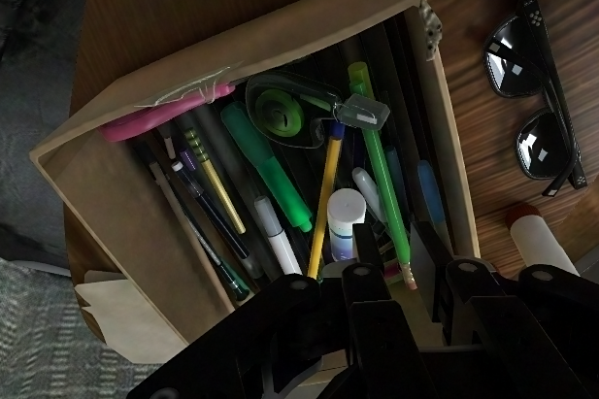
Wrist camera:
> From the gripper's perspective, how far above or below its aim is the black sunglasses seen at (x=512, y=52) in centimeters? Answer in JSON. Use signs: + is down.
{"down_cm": -7.1}
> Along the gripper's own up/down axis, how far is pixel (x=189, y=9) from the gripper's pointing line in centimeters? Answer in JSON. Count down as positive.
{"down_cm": -9.7}
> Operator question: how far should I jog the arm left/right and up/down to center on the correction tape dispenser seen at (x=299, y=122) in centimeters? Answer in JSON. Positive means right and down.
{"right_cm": -3.9, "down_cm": -3.4}
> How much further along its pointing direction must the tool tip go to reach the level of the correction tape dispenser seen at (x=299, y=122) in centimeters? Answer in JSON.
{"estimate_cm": 8.8}
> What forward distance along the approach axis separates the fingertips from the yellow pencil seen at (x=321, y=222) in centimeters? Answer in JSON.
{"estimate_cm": 10.7}
